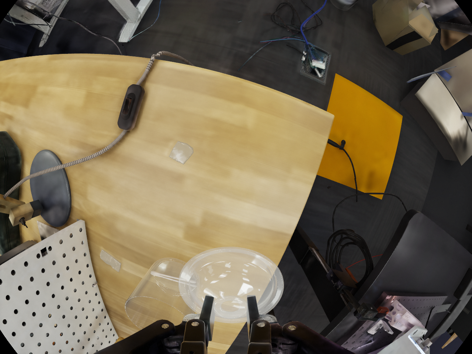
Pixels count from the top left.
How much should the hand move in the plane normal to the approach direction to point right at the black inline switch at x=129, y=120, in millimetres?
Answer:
The in-plane displacement from the gripper axis to the black inline switch at x=129, y=120 amounts to 135 mm left and 184 mm up.
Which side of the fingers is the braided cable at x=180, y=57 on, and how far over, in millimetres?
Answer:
Measured left/right from the fingertips, the braided cable at x=180, y=57 sits 87 mm left.
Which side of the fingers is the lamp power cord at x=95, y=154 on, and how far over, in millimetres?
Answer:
Measured left/right from the fingertips, the lamp power cord at x=95, y=154 sits 196 mm left.
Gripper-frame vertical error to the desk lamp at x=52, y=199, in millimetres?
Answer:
The up/down move of the end effector in its own frame that lines it up with the desk lamp at x=52, y=199 is 69 mm up.
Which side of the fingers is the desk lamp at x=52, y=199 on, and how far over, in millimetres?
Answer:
Measured left/right from the fingertips, the desk lamp at x=52, y=199 sits 338 mm left.
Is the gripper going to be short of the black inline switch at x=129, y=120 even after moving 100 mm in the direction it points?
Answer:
No.
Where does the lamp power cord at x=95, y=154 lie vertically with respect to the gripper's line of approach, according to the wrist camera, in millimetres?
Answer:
In the tool frame, the lamp power cord at x=95, y=154's up/down displacement from the approach line is 142 mm up.
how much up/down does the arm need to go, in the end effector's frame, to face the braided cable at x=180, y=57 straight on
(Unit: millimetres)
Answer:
Relative to where the jaws point in the wrist view, the braided cable at x=180, y=57 is 309 mm up.
